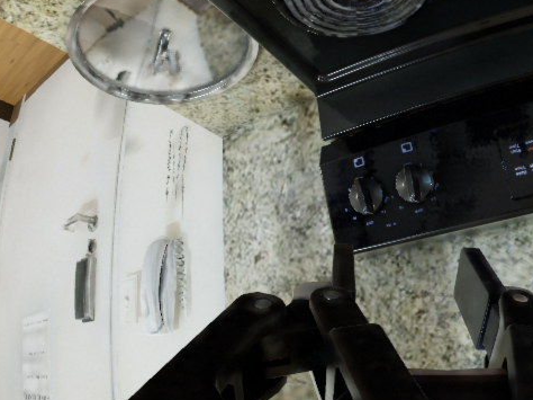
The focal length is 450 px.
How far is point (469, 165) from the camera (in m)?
0.56
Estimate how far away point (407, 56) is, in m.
0.63
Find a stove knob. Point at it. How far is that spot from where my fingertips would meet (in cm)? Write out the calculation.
Where the fingertips would meet: at (404, 268), depth: about 16.9 cm
Stove knob: at (407, 186), depth: about 56.7 cm
Ahead = object depth - fingertip depth = 56.7 - 16.9 = 39.8 cm
Right of the fingertips: about 8.1 cm
Down from the fingertips: about -10.0 cm
Total distance = sqrt(ahead^2 + right^2 + down^2) = sqrt(39.8^2 + 8.1^2 + (-10.0)^2) = 41.8 cm
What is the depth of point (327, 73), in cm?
67.4
